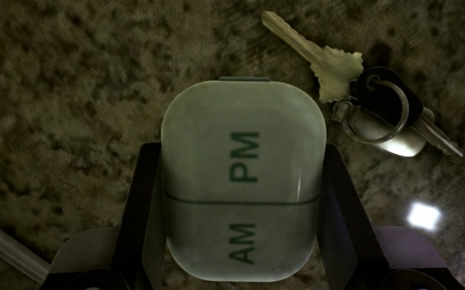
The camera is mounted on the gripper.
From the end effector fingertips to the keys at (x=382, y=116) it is 7.2 cm.
